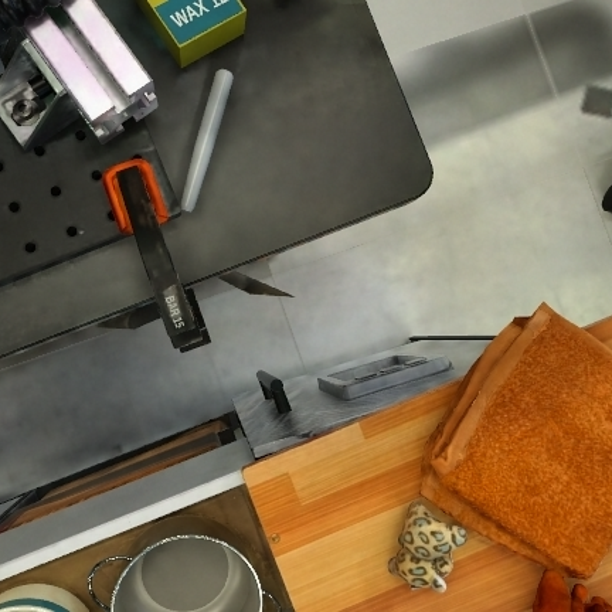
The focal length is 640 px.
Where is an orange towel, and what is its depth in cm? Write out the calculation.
Pixel: (584, 410)
Edge pixels: (491, 540), (610, 348)
Size in pixels = sqrt((610 - 491)^2 + (540 - 348)^2) = 226 px
Real size: about 18.7 cm
Depth = focal length * real size / size in pixels = 640 * 18.7 / 226 = 53.0 cm
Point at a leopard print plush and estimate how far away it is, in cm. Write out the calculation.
Pixel: (429, 554)
Edge pixels: (411, 586), (439, 519)
Size in pixels = sqrt((439 - 411)^2 + (586 - 519)^2) = 73 px
Real size: about 6.0 cm
Depth = focal length * real size / size in pixels = 640 * 6.0 / 73 = 52.6 cm
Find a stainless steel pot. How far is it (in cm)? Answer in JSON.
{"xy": [163, 561], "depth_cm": 60.7}
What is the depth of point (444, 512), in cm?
53.0
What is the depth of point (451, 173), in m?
1.148
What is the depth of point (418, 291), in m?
1.134
